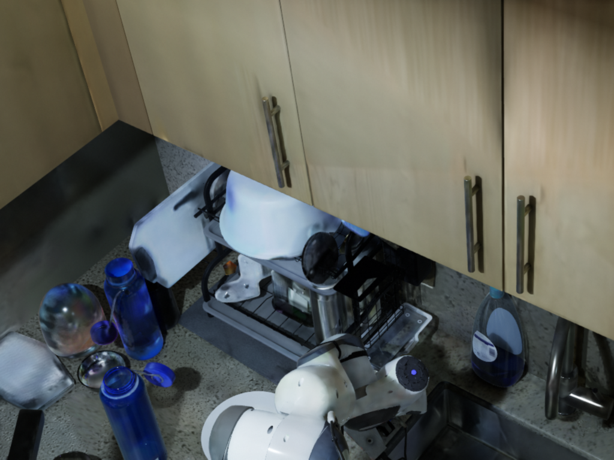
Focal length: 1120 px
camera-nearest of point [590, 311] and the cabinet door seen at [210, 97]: point [590, 311]
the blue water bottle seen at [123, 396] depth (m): 2.2
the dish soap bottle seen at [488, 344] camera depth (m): 2.4
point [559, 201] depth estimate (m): 1.6
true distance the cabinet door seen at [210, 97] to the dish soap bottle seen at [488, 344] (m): 0.8
